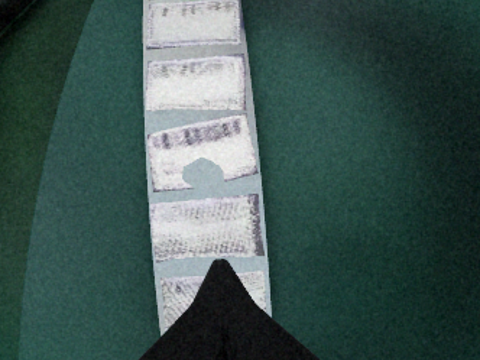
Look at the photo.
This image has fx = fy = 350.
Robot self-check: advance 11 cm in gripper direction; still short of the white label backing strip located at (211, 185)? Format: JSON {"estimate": false}
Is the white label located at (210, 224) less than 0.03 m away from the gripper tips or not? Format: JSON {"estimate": false}
